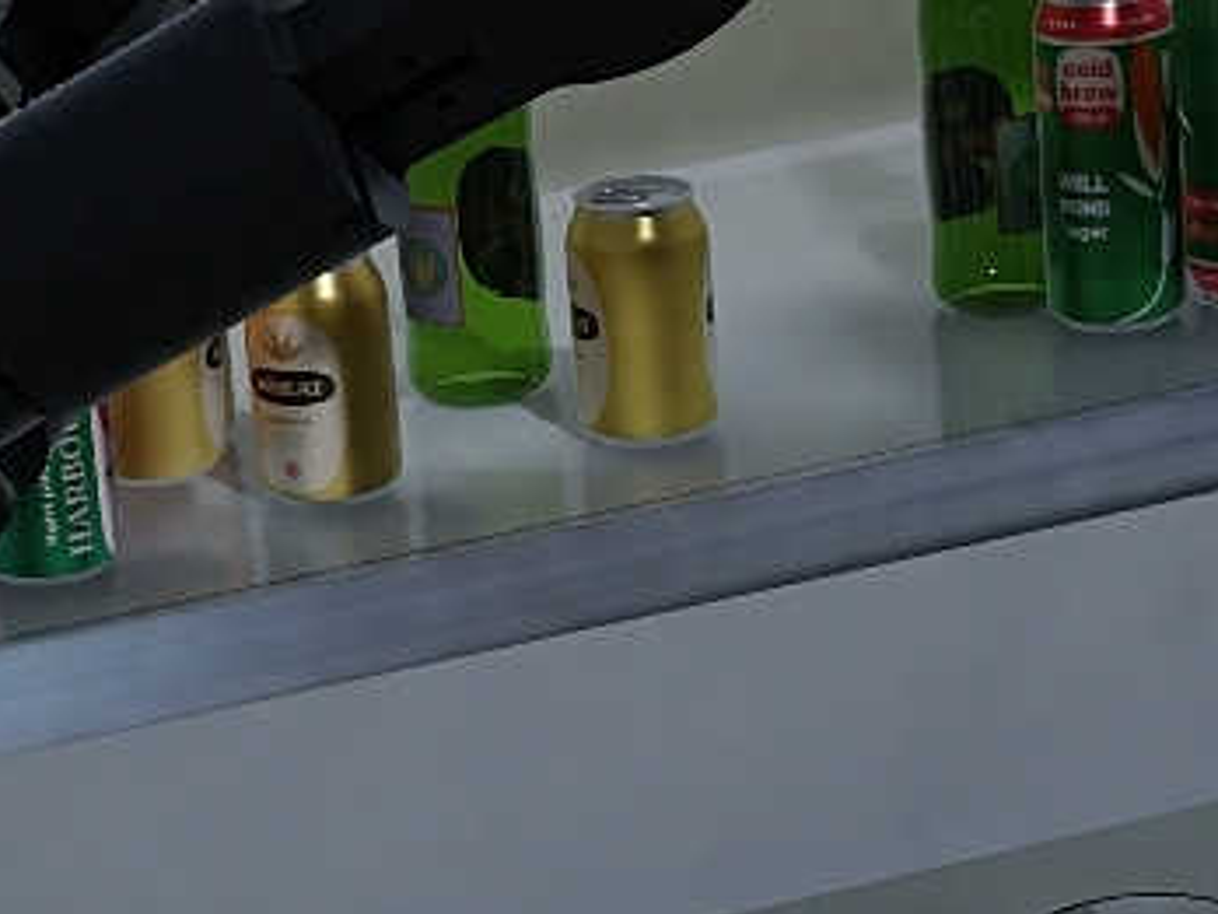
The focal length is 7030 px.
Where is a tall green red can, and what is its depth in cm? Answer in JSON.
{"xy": [1079, 106], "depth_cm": 328.7}
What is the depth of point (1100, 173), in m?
3.29
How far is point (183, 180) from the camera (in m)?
2.49
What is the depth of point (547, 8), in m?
2.49
